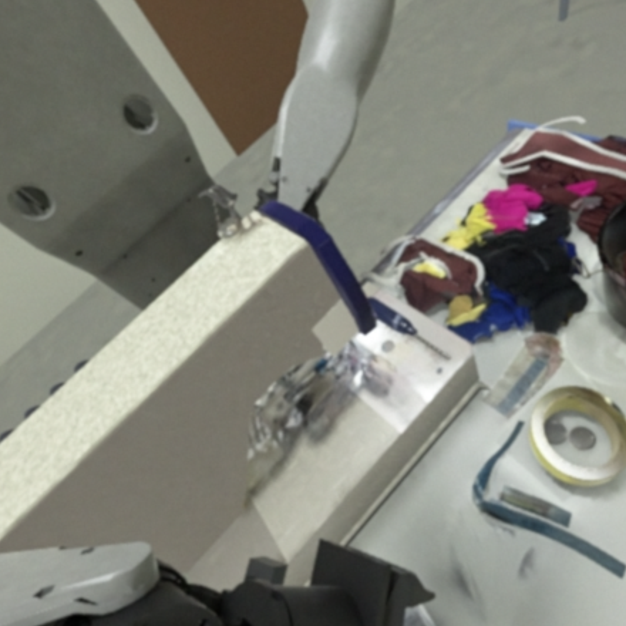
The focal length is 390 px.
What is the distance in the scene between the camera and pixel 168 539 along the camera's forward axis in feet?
1.241

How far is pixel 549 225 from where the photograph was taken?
1.759 ft

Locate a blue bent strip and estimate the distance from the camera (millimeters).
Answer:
(494,511), 407 millimeters

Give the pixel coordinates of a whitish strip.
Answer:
(520, 372)

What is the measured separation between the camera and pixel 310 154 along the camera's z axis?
18.66 inches

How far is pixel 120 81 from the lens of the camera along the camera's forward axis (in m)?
0.367

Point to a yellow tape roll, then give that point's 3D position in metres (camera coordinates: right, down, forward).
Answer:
(621,447), at (0.310, 0.136, 0.354)

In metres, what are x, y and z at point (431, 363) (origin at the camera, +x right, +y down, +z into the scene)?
(0.138, 0.060, 0.434)

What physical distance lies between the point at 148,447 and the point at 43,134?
10.60 inches

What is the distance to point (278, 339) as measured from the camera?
34.1 centimetres

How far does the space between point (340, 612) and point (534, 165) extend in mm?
700

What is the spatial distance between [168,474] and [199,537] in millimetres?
121

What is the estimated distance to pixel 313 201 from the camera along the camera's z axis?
488mm

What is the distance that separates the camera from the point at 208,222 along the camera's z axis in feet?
1.760

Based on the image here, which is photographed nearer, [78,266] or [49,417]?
[49,417]

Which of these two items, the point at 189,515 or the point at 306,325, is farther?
the point at 189,515

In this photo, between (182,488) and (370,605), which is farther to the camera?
(182,488)

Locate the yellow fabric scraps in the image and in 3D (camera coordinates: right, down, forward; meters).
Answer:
(471, 222), at (0.247, -0.136, 0.587)

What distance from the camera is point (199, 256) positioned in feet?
1.808

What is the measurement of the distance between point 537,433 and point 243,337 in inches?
13.08

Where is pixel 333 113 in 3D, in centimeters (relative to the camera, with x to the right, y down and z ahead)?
(2.8, -23.6, 48.2)
